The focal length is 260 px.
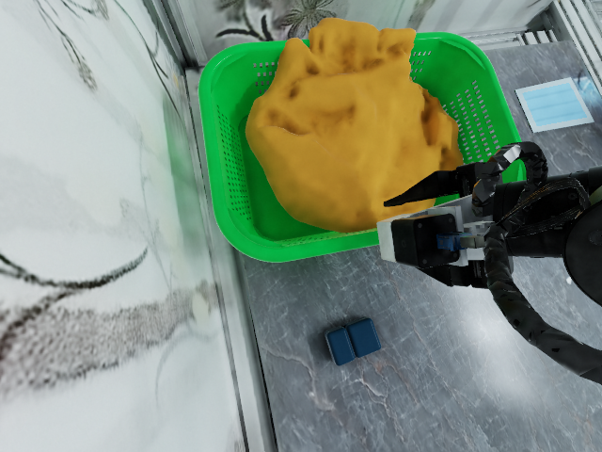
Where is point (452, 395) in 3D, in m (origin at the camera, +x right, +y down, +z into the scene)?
(0.203, 0.227, 0.350)

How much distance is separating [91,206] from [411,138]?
38.1 cm

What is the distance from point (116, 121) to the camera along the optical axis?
0.208m

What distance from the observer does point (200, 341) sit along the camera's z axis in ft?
0.903

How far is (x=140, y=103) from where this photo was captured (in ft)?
0.871

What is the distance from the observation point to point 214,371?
29.4cm

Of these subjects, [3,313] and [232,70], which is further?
[232,70]

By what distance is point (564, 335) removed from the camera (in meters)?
0.085

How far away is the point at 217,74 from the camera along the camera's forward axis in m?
0.300

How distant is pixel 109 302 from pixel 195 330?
5.16 inches

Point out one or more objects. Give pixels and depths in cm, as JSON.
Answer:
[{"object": "blue face mask", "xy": [538, 99], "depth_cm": 47.0}, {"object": "dark blue small case", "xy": [366, 342], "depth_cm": 32.9}]

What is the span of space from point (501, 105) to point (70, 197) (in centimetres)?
44.8

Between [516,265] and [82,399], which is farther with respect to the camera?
[516,265]

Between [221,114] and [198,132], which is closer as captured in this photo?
[221,114]

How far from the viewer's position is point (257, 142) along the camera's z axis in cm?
31.2

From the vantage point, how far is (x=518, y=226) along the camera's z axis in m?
0.167

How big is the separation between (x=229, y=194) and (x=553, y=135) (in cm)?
56.7

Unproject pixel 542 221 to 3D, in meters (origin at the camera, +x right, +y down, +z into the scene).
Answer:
(0.154, -0.003, 0.167)
